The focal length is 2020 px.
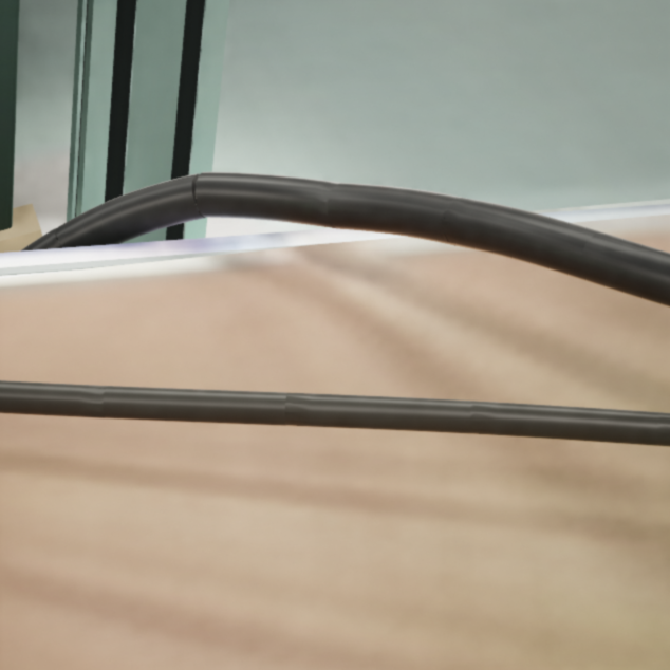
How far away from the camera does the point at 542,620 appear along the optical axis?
0.40m

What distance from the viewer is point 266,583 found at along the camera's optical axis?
1.302ft

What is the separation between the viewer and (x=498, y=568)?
16.10 inches

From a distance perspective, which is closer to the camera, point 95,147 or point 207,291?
point 207,291

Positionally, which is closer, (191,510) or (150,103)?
(191,510)

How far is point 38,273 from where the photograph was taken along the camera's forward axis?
0.48 metres

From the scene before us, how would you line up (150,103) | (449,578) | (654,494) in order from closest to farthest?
(449,578) < (654,494) < (150,103)

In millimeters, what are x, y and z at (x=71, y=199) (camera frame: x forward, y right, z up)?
(1237, -161, 83)

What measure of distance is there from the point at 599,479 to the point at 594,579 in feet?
0.11

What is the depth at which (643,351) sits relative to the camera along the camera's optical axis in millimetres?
476

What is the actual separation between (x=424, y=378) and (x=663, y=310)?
0.07 metres

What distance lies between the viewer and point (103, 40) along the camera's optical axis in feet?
3.76

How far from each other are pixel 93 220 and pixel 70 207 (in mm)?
759

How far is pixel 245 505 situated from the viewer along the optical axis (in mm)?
415

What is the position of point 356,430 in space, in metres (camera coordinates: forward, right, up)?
(0.439, 0.005, -0.021)

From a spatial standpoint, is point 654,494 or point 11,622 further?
point 654,494

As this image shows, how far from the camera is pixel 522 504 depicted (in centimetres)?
42.6

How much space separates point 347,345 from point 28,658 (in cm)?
12.3

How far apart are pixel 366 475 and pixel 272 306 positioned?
0.06 meters

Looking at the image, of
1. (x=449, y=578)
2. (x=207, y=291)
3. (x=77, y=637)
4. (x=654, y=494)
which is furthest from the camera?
(x=207, y=291)

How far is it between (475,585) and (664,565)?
0.136 ft

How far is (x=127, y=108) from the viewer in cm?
117.9

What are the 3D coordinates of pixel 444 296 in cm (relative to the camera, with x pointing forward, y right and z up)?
(48.5, 2.6, 0.9)
